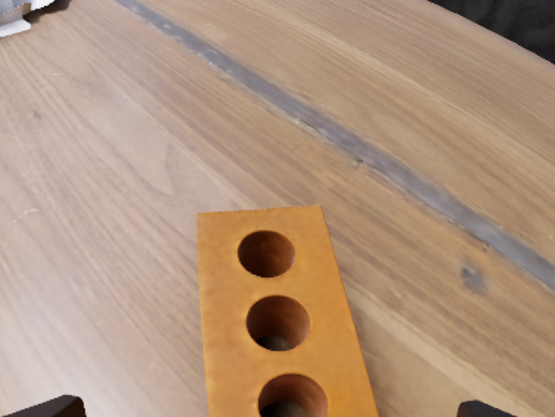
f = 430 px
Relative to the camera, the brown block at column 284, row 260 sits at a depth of 0.173 metres.
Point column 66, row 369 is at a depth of 0.155 metres.
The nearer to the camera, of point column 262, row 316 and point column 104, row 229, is point column 262, row 316.
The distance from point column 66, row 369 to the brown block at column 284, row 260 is 0.101 metres.
